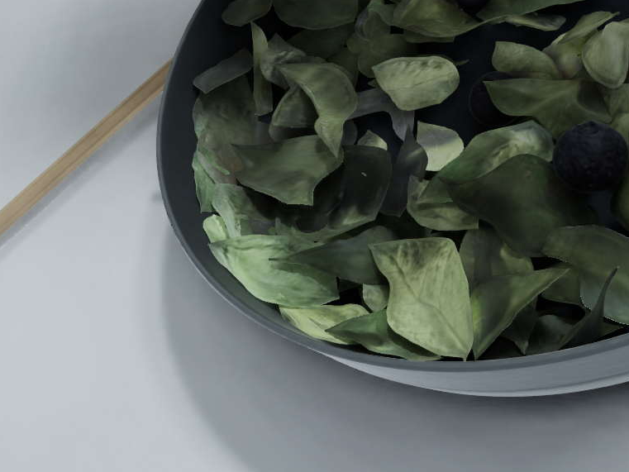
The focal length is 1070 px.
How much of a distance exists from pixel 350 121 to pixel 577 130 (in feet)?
0.30

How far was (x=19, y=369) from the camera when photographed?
0.33 metres

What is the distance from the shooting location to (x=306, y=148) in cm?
31.3

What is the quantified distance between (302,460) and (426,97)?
0.11 m

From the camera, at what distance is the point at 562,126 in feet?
0.87

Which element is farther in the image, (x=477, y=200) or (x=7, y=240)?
(x=7, y=240)

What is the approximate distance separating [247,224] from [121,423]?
0.07 m

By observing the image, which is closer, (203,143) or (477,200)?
(477,200)

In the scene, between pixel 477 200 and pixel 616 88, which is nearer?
pixel 477 200

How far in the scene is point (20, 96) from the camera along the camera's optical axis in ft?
1.38

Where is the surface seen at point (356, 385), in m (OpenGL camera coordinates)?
(0.011, -0.038, -0.274)

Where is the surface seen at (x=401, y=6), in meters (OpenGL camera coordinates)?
(0.026, 0.070, -0.325)

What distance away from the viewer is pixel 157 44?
0.40 meters

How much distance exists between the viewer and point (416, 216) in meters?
0.27

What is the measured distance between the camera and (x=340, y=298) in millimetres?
287

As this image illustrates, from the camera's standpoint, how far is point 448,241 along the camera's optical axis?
0.26 m

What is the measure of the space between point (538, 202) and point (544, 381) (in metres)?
0.05
